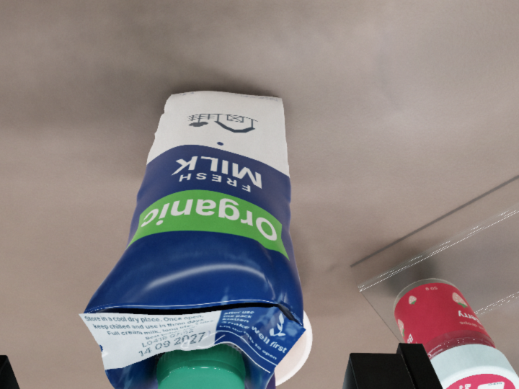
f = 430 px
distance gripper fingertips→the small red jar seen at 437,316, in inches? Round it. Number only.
9

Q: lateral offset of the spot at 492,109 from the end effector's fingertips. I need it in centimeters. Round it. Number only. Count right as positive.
+18

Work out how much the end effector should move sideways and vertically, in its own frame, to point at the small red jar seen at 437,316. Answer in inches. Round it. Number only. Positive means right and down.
+6, +5

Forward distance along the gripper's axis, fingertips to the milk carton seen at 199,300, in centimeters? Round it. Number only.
2

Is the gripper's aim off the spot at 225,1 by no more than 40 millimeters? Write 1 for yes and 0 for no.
0

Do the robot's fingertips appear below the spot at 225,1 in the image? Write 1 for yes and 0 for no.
1

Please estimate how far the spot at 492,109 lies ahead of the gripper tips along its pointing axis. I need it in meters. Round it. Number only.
0.21

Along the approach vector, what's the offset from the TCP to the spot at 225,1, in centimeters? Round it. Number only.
21

